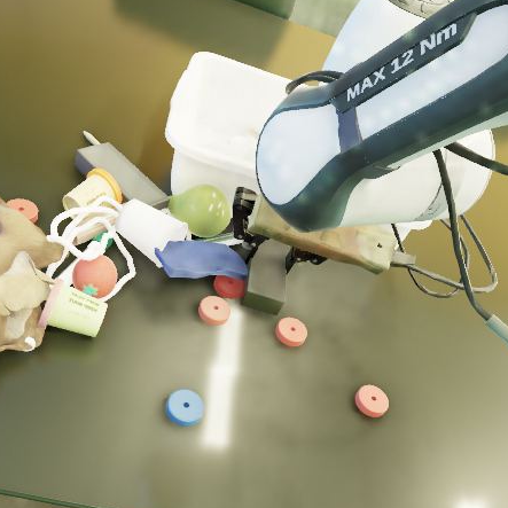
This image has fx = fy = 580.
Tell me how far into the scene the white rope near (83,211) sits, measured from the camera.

~0.610 meters

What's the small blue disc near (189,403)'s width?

~0.037 meters

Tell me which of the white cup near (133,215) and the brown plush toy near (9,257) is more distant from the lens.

the white cup

